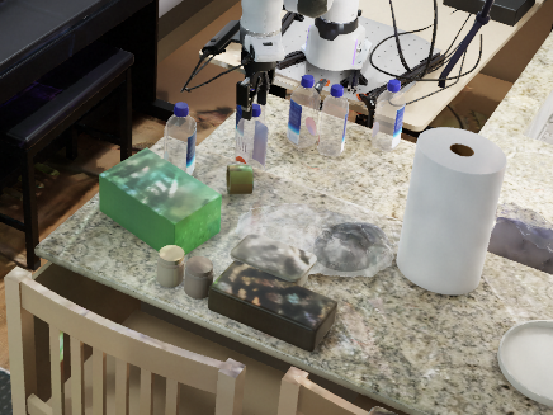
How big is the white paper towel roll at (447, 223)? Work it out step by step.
Real size ≈ 31.3 cm
Endpoints: (434, 291), (466, 130)
Size in pixels = √((466 − 434)² + (291 − 130)²) = 164 px
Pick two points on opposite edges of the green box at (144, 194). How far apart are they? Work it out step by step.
Real size ≈ 25.2 cm
Endpoints: (106, 170), (212, 237)
Size in pixels = √((212 − 106)² + (237 − 170)²) = 125 px
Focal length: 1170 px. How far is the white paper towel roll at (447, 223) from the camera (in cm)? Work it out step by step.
Depth = focal length × real size / size in pixels = 1170 × 31.3 / 164 = 223.3 cm
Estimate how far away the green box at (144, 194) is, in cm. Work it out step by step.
Depth = focal length × real size / size in pixels = 1170 × 25.2 / 125 = 235.9 cm
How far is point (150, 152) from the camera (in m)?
2.409
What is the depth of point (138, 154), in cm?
240.3
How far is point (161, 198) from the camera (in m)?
2.279
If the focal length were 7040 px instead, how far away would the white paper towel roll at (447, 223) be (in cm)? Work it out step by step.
Depth = focal length × real size / size in pixels = 7040 × 31.3 / 164 = 1343.6 cm
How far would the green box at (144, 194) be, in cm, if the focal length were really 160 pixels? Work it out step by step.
Depth = focal length × real size / size in pixels = 160 × 25.2 / 125 = 32.3 cm
